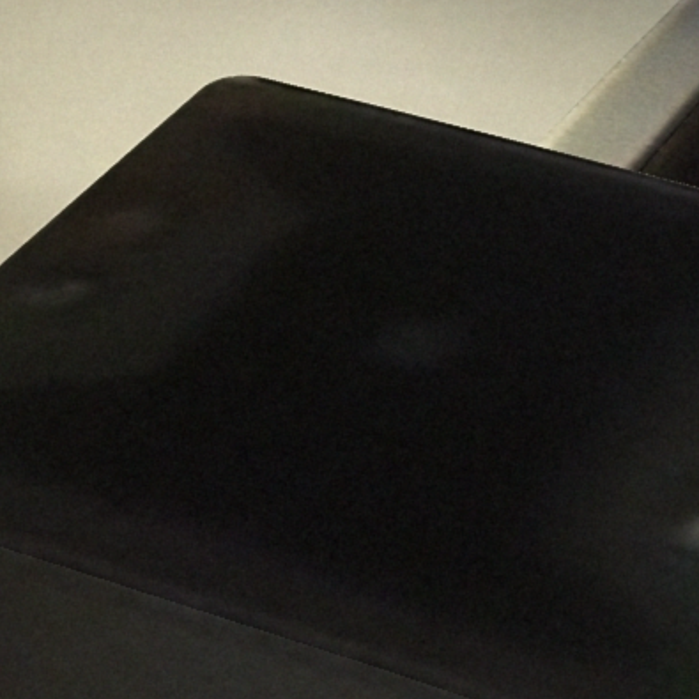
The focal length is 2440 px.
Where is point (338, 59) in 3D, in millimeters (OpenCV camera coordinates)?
(-2, -63, 534)

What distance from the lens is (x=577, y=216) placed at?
34.2 cm

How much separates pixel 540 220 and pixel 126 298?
60 millimetres

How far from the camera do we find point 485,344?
1.031 feet

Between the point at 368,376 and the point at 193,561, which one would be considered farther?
the point at 368,376

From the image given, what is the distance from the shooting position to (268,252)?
332mm

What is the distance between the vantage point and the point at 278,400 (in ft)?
0.99

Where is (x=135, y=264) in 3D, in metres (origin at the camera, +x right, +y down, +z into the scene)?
(-0.028, -0.011, 0.329)

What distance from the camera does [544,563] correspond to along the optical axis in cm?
27.7

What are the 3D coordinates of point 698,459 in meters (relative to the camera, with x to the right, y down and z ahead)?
(0.042, 0.013, 0.295)

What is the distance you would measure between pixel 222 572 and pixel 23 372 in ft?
0.15

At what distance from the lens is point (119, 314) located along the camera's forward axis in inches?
12.53

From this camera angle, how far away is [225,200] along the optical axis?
343 millimetres

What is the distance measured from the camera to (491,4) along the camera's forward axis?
56.0 centimetres

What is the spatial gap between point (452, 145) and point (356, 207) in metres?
0.02

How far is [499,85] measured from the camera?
0.53m

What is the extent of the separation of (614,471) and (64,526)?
66 millimetres

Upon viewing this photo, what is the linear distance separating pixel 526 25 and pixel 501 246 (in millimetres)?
226

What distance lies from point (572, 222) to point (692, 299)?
0.080 ft
